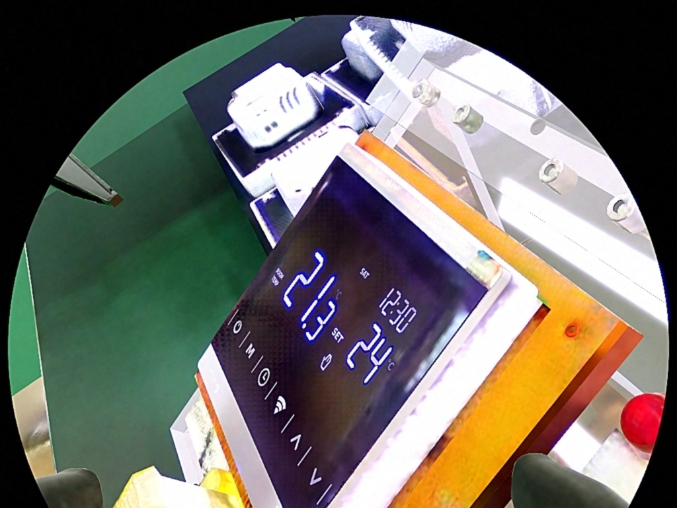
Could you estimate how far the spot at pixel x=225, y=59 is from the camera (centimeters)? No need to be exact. The depth is 79 cm.
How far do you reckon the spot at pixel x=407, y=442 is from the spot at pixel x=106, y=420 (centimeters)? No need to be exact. It's about 30 cm.
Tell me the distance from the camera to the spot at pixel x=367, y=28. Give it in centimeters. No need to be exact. That's 46 cm.
